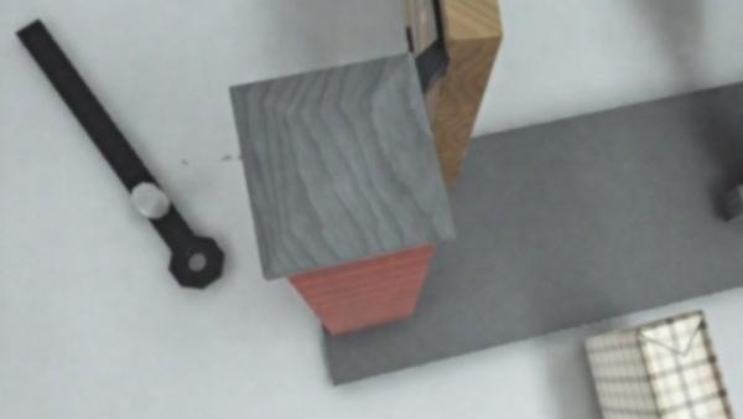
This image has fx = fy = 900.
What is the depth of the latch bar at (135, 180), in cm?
48.0
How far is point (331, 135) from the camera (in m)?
0.209
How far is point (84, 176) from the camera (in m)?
0.461
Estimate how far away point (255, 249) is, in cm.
45.9
